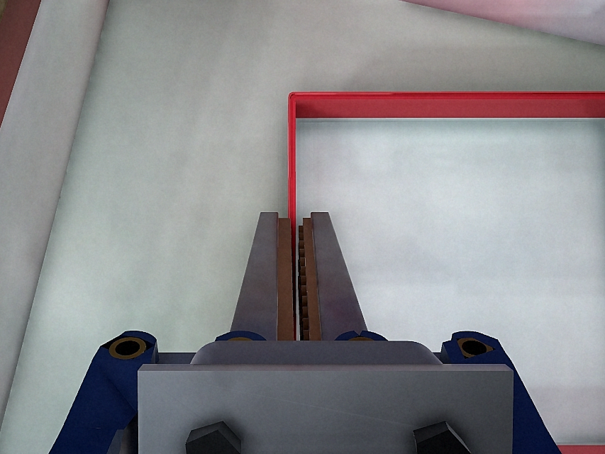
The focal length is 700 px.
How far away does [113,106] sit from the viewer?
0.21m

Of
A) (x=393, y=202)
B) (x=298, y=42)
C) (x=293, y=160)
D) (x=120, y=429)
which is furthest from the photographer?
(x=298, y=42)

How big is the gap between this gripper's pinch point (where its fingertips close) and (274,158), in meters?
0.04

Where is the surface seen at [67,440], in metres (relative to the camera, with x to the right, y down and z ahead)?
(-0.032, 0.029, 0.095)

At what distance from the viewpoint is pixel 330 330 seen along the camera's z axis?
0.13 m

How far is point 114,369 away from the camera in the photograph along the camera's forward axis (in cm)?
11.0

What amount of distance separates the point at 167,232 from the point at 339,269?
0.249 feet

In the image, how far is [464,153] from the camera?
0.640 ft

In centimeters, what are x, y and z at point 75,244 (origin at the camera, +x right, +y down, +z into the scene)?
(-6.7, 0.5, 20.3)

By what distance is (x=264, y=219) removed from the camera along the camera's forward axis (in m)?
0.17

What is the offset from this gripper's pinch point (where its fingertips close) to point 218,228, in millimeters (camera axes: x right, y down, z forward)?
(-23, -7, 32)

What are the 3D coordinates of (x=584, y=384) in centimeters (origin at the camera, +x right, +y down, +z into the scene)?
(7.5, 4.2, 18.8)

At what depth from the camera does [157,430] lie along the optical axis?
1.97 inches

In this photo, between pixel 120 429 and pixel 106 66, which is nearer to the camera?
pixel 120 429

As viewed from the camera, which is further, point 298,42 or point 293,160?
point 298,42

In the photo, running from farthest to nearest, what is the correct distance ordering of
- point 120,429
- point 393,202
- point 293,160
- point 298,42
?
point 298,42 > point 393,202 > point 293,160 > point 120,429

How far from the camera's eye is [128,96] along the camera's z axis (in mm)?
209

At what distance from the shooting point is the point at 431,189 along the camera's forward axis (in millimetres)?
194

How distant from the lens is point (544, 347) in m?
0.19

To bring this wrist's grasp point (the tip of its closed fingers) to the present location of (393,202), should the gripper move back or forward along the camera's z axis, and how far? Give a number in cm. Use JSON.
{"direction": "forward", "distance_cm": 1.9}

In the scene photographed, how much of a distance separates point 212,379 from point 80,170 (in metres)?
0.17

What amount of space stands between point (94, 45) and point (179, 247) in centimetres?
6.5

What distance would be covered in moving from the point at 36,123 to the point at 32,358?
0.231 feet

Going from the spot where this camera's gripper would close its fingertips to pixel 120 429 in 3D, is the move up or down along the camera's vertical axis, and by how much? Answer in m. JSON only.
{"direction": "down", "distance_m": 0.022}

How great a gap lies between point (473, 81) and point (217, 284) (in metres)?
0.10

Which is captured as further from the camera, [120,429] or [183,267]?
[183,267]
